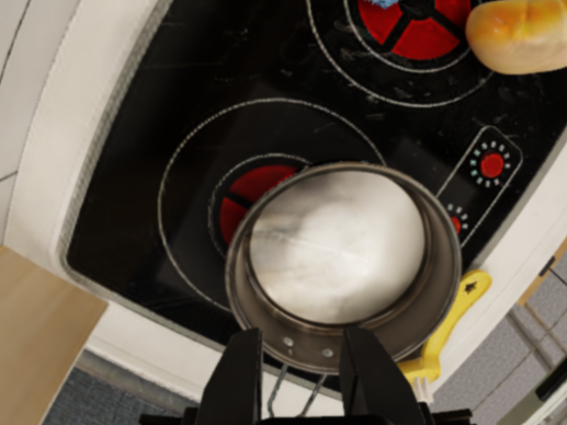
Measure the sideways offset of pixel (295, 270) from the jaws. left: 2 mm
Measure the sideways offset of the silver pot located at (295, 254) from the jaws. left: 2 mm
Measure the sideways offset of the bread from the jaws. right: 78 mm
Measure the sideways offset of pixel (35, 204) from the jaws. left: 135 mm
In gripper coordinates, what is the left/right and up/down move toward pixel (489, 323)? right: 115 mm; down: 35 mm
